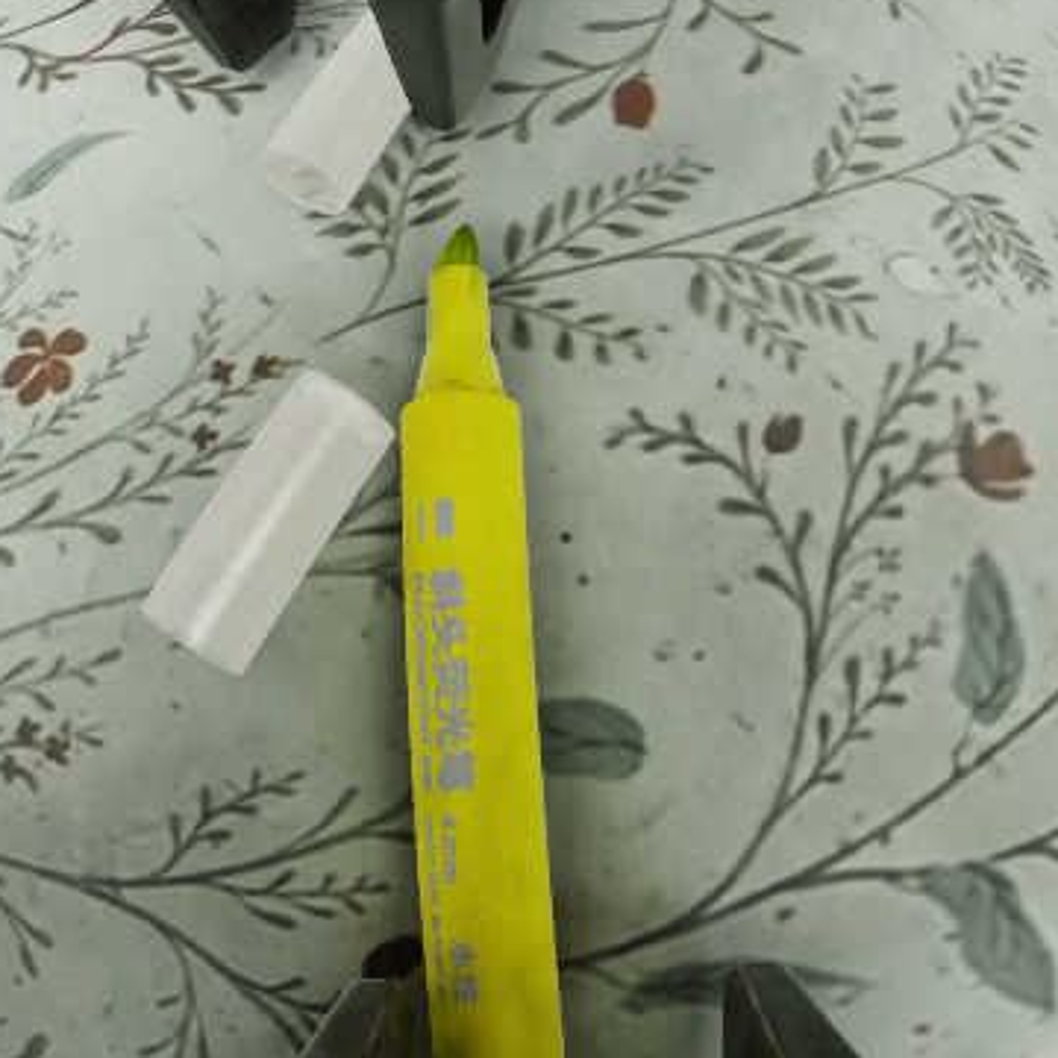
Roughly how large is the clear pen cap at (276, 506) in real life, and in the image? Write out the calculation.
True size ≈ 3.6 cm
Endpoints: (187, 646), (351, 390)
Apparent size = sqrt((351 - 187)^2 + (646 - 390)^2) = 304 px
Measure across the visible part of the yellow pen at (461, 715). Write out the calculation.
True size ≈ 1.5 cm
Endpoints: (409, 720), (537, 710)
Apparent size = sqrt((537 - 409)^2 + (720 - 710)^2) = 128 px
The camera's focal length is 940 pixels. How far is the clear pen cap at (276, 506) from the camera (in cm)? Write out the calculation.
Distance from the camera = focal length * true size / apparent size = 940 * 3.6 / 304 = 11.1 cm
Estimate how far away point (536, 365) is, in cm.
12.9
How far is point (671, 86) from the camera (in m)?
0.145
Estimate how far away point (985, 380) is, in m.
0.133
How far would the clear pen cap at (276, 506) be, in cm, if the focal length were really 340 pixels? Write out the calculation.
Distance from the camera = focal length * true size / apparent size = 340 * 3.6 / 304 = 4.0 cm
